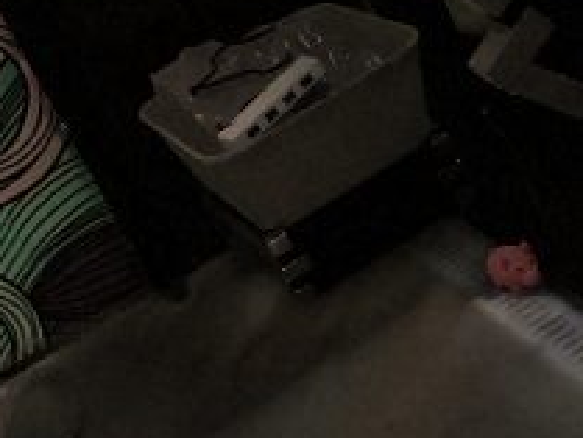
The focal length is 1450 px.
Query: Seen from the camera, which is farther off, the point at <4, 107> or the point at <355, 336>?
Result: the point at <4, 107>
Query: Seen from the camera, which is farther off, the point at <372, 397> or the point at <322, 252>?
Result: the point at <322, 252>
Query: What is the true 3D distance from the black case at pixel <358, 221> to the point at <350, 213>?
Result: 1.0 centimetres
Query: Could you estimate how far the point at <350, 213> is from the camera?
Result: 112.9 centimetres
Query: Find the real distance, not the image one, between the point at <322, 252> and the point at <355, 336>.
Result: 9.4 centimetres
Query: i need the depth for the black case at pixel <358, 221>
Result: 113.4 centimetres
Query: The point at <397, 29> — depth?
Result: 115.1 centimetres
